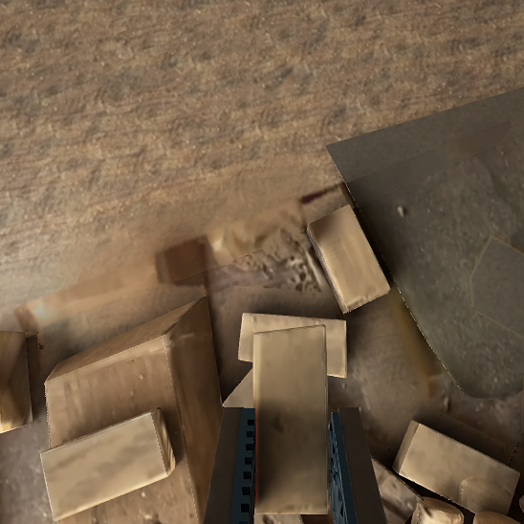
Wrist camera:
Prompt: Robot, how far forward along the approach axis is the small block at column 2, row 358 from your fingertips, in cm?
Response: 5.0 cm

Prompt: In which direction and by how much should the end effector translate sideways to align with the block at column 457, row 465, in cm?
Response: Right 7.2 cm

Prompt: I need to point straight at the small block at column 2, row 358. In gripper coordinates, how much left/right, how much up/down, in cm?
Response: Left 12.0 cm; down 1.4 cm

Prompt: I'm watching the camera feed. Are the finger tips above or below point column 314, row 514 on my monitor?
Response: Above

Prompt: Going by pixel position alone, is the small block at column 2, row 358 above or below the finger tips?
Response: Above

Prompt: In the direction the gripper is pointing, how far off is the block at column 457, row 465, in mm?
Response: 30 mm

